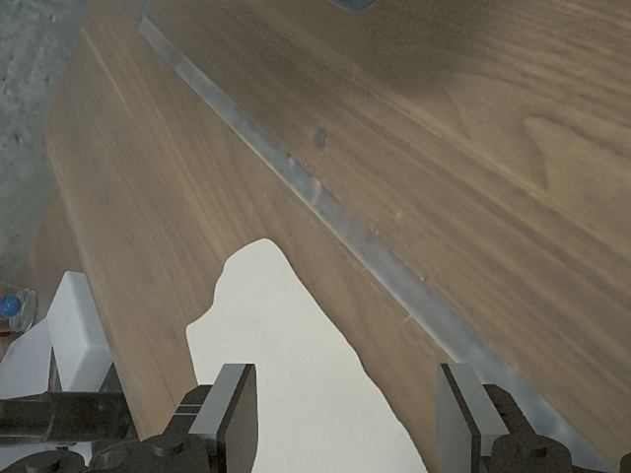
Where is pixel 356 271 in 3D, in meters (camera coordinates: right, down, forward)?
(0.024, 0.020, 0.382)

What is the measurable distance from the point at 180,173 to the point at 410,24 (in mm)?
276

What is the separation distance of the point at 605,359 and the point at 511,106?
0.128m

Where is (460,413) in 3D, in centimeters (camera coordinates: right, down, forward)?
(2.7, 3.3, 12.3)

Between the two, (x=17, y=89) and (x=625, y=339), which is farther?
(x=17, y=89)

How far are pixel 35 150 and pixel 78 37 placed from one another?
0.192 metres

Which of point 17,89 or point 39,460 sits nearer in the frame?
point 39,460

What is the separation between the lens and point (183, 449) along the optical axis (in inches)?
4.26

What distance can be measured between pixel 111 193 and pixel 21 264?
49.4 centimetres

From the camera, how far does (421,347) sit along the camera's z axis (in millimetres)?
332

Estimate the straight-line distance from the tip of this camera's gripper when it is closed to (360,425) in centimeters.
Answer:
21.0

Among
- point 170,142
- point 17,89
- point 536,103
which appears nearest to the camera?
point 536,103

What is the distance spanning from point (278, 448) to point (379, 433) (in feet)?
0.281

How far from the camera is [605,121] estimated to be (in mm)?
279

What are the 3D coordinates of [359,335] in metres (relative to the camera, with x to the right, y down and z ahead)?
(0.024, 0.055, 0.369)

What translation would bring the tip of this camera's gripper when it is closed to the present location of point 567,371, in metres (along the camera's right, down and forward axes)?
(0.095, 0.015, 0.121)

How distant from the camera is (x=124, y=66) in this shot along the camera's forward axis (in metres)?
0.768

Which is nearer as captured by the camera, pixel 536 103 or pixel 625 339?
pixel 625 339

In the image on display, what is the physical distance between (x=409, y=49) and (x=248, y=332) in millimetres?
210

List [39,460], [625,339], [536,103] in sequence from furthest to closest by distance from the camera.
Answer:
[536,103] → [625,339] → [39,460]

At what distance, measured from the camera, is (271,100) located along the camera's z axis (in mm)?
496

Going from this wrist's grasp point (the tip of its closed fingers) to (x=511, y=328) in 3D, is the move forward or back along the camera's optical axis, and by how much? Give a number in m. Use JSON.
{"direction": "forward", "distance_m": 0.146}

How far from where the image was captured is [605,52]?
11.27 inches

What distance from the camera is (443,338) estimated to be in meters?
0.323

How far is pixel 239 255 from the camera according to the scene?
0.477m

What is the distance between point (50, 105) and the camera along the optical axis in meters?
0.998

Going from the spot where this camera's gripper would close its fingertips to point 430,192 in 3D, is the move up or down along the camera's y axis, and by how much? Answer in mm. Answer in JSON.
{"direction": "up", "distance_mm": 62}
